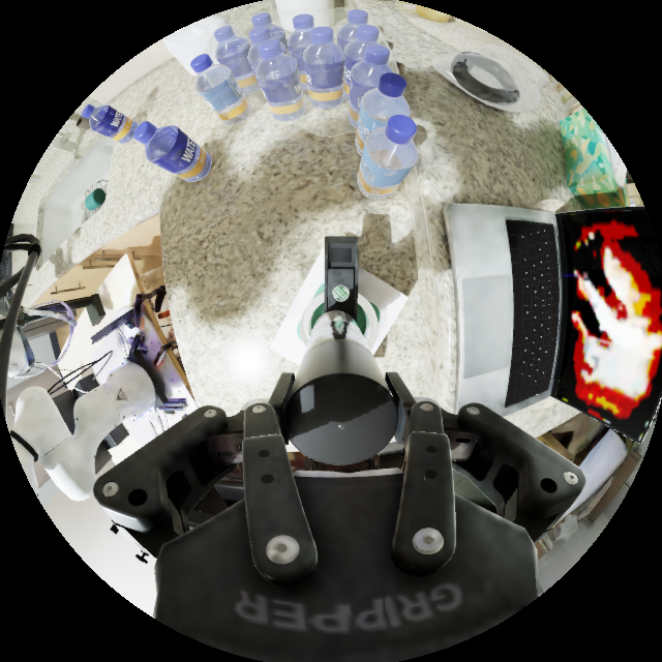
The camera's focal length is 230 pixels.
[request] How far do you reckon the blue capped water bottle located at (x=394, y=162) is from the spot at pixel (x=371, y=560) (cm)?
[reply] 29.8
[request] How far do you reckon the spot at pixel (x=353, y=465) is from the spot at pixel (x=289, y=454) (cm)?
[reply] 47.5
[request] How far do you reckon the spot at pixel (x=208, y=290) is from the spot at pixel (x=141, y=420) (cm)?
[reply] 63.1
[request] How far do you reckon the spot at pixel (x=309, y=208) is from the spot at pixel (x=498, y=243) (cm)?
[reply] 28.6
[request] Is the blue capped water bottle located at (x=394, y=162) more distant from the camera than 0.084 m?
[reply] Yes
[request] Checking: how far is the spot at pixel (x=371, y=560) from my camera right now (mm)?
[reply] 28
